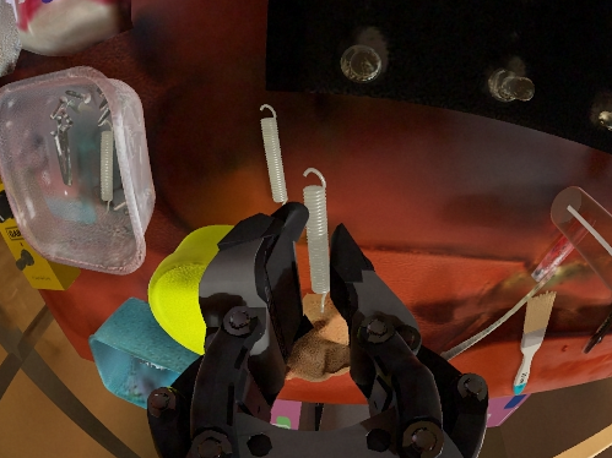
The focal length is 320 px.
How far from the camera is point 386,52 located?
0.385 ft

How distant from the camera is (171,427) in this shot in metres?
0.066

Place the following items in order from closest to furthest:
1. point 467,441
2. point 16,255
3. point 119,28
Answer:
point 467,441, point 119,28, point 16,255

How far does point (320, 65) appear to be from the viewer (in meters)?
0.125

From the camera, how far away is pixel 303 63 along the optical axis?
0.411ft

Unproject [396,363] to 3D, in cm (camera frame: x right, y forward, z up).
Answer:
(2.1, 7.0, -3.2)

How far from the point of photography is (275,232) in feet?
0.306

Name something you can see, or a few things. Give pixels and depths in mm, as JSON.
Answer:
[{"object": "flat paintbrush", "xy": [531, 341], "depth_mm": 235}, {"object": "spring", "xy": [320, 255], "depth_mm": 128}, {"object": "clear bottle", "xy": [608, 238], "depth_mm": 117}, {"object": "clear tub", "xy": [86, 227], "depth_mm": 194}]

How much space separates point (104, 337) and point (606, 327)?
0.461 metres

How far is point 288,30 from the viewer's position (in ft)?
0.382

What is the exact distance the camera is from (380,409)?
0.075m

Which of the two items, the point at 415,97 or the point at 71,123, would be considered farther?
the point at 71,123

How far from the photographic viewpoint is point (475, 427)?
6.1 cm

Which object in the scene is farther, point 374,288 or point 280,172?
point 280,172

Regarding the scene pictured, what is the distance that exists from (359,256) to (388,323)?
34 millimetres

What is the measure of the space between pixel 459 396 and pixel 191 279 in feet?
0.489

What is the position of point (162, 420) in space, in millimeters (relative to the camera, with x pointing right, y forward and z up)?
(-39, 69, -50)

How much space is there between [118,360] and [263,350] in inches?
10.49
